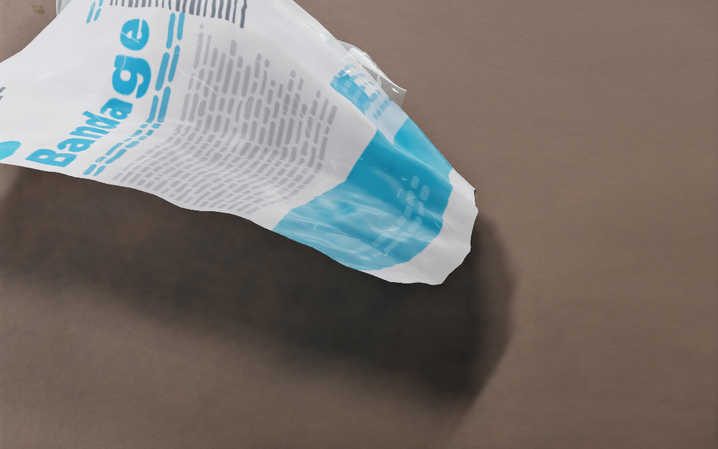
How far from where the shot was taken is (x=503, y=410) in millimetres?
501

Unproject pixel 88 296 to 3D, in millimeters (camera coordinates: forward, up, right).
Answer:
(499, -14, -54)

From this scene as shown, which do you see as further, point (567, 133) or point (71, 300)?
point (567, 133)

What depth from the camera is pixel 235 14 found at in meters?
0.530

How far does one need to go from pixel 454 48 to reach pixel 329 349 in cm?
12.4

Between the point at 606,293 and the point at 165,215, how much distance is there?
0.315ft

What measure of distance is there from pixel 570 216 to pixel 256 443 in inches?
4.51

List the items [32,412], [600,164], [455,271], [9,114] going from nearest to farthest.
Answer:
[32,412] < [9,114] < [455,271] < [600,164]

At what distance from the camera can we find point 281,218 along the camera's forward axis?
48.1 cm

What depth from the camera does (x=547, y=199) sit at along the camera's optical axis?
56.2cm

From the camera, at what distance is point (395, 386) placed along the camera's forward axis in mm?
499

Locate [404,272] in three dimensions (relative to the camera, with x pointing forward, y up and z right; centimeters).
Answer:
(49.0, -0.9, 0.9)

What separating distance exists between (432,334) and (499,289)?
0.080 feet

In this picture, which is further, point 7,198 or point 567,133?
point 567,133

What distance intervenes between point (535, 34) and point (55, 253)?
0.526 feet

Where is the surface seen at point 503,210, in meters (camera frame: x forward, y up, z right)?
(0.555, 0.003, 0.032)

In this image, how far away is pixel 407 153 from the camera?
52.7 centimetres

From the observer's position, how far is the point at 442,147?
0.569 m

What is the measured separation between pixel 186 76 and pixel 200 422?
0.268 ft

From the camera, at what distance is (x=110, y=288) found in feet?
1.649

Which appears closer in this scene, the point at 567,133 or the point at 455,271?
the point at 455,271

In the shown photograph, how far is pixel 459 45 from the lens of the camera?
0.605m

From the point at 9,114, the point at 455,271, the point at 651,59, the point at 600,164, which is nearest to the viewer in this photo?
the point at 9,114
